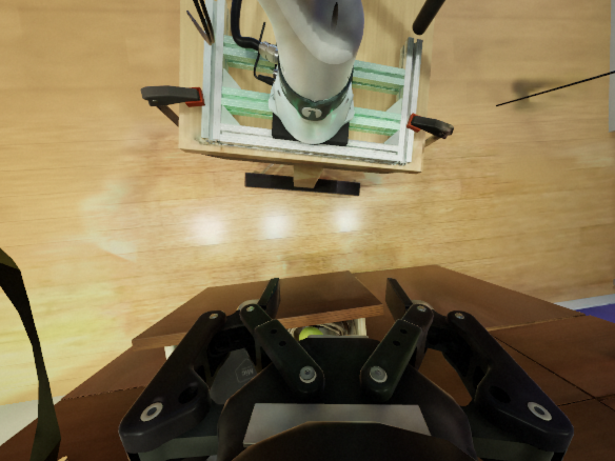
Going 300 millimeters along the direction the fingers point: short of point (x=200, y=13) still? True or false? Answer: False
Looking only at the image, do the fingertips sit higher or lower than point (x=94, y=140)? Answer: Lower
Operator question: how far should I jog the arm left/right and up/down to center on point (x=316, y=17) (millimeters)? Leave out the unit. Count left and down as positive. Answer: (15, -241)
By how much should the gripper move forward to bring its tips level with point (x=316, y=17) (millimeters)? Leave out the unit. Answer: 98
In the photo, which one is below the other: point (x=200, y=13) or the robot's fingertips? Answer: The robot's fingertips
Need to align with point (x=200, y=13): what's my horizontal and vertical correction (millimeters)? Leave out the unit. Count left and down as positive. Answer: (146, -265)
